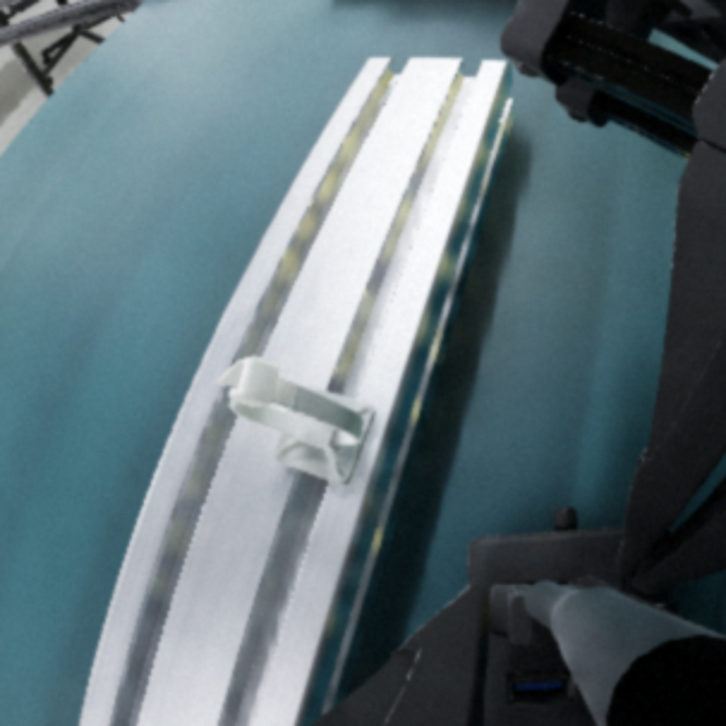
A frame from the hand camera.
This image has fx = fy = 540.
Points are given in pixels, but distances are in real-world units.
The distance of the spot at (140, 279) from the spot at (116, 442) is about 7.1 centimeters.
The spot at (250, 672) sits 11.7 centimeters from the camera.
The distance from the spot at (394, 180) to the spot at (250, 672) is 14.3 centimeters.
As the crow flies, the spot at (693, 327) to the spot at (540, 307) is 9.4 centimeters.
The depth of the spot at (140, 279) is 21.4 centimeters.
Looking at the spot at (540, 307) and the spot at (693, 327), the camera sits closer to the spot at (693, 327).
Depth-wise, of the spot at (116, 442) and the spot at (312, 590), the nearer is the spot at (312, 590).
